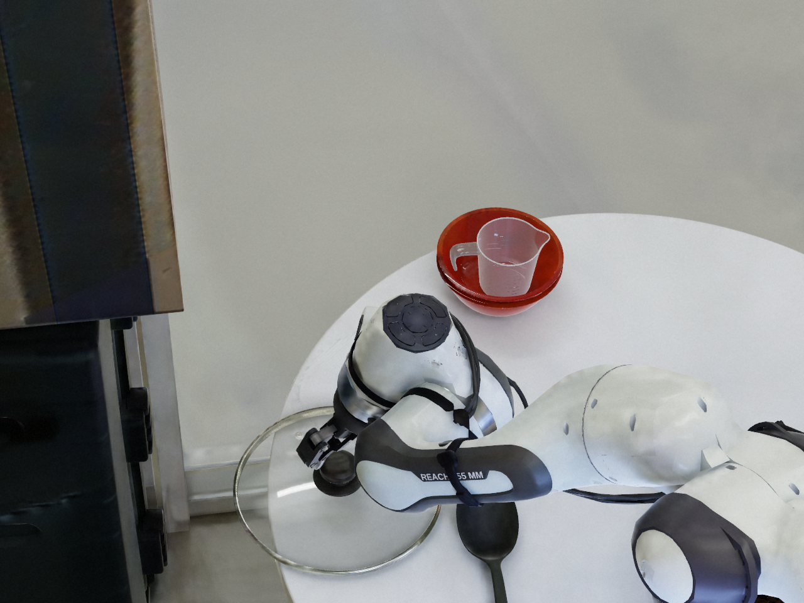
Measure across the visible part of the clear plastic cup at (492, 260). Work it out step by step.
Physical size ~ 9.9 cm
Edge pixels: (481, 288), (511, 217)
Size in the image = sqrt((511 - 481)**2 + (288 - 217)**2) = 77 px
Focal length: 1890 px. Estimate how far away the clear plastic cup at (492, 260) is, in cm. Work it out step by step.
Depth = focal length * physical size / size in the image = 1890 * 9.9 / 77 = 243.0 cm
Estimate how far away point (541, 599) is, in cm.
215.8
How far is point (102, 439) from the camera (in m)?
2.284
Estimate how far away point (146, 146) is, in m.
1.967
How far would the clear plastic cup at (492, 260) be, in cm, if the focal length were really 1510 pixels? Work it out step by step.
Depth = focal length * physical size / size in the image = 1510 * 9.9 / 77 = 194.1 cm
